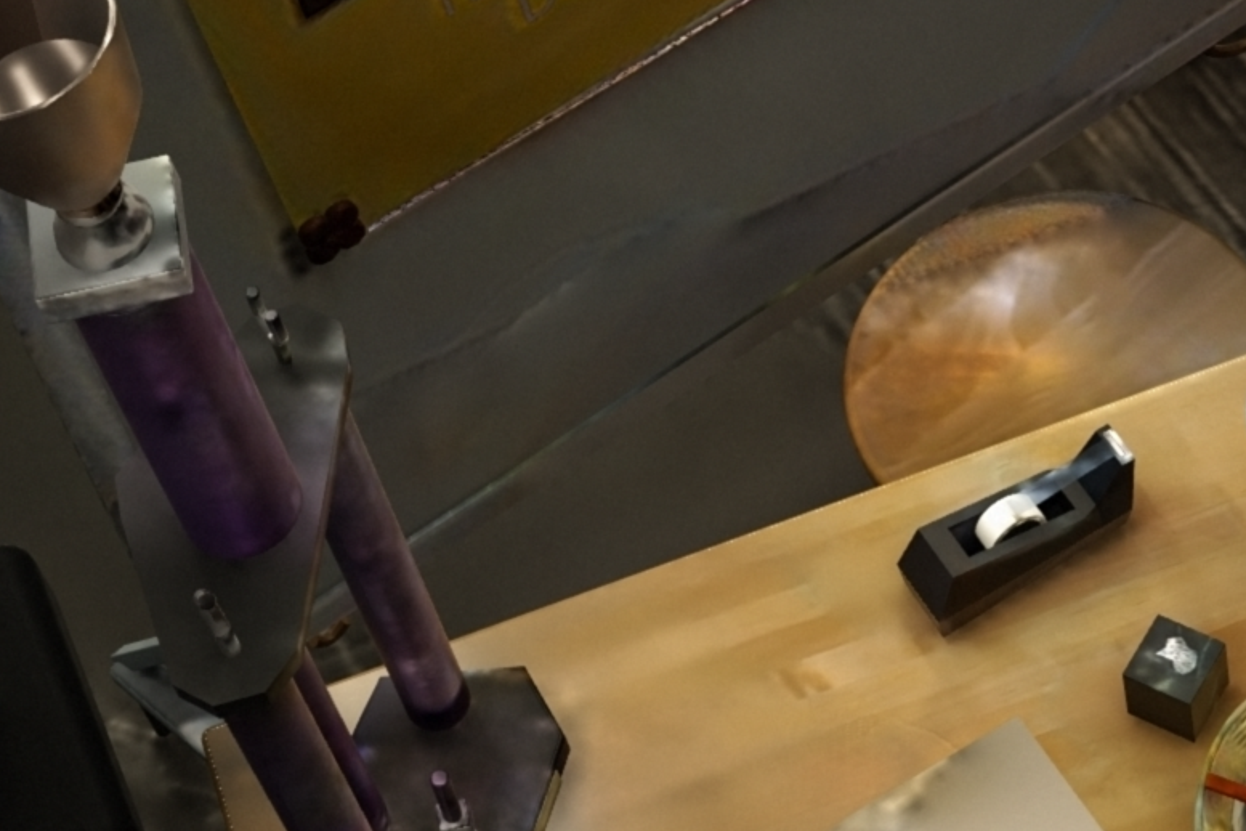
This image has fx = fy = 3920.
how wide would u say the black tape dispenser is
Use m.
About 0.06 meters.
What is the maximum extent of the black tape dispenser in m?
About 0.16 meters.
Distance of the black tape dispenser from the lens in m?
About 2.44 meters.
